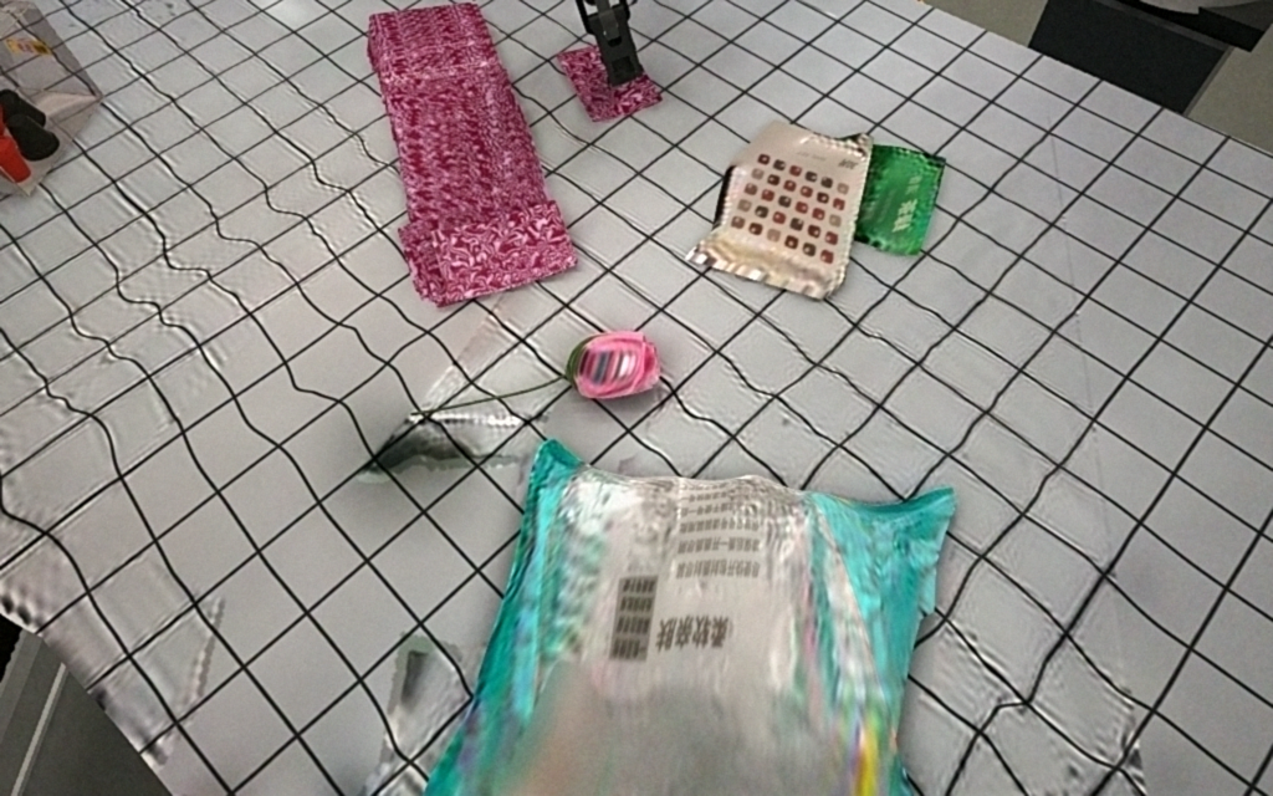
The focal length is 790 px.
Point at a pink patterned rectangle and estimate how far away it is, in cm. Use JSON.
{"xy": [512, 259], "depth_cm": 52.8}
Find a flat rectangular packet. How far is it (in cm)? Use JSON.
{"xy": [786, 241], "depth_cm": 52.4}
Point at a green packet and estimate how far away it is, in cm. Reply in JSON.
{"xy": [888, 195], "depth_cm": 54.3}
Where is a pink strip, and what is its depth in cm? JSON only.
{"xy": [495, 159], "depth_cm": 57.4}
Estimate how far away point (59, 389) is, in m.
0.487
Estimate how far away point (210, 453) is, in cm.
46.8
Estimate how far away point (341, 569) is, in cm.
43.0
